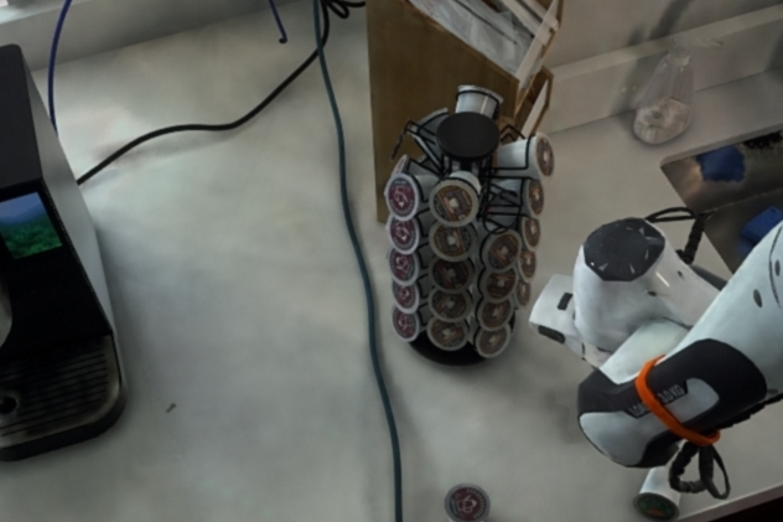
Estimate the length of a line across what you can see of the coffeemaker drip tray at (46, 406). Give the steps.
Physical size ≈ 12.9 cm
Edge pixels: (31, 354), (58, 449)
Size in pixels = √((58 − 31)² + (449 − 354)²) = 99 px
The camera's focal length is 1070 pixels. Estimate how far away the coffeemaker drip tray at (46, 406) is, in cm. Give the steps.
Depth = focal length × physical size ÷ size in pixels = 1070 × 12.9 ÷ 99 = 139.4 cm
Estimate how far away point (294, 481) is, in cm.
126.0
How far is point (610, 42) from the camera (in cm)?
147.6
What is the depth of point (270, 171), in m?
1.545
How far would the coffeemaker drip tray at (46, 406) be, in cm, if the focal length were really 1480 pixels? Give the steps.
Depth = focal length × physical size ÷ size in pixels = 1480 × 12.9 ÷ 99 = 192.8 cm
